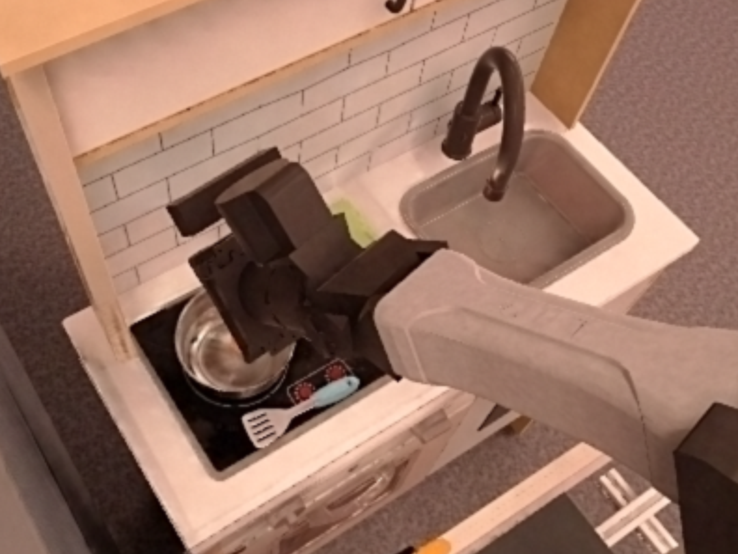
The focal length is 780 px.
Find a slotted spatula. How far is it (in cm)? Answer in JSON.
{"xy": [325, 396], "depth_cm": 76.4}
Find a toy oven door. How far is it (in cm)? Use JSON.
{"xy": [375, 487], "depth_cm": 88.8}
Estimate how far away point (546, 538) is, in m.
0.71
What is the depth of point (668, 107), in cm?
185.6
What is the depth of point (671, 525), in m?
1.38
